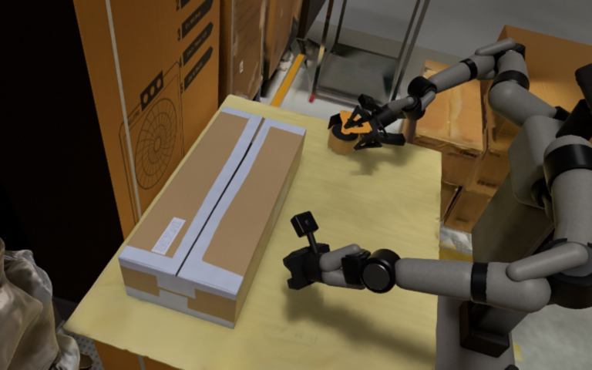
1. Depth of the brown cardboard box at x=235, y=225 from the viewer? Give it in mm.
1008 millimetres.
2. Which object has the greater depth, the surface at x=230, y=166 or the surface at x=546, y=207?
The surface at x=230, y=166.
3. Calculate the distance from the surface at x=230, y=166 to the brown cardboard box at x=235, y=225. Give it in mm.
200 millimetres.
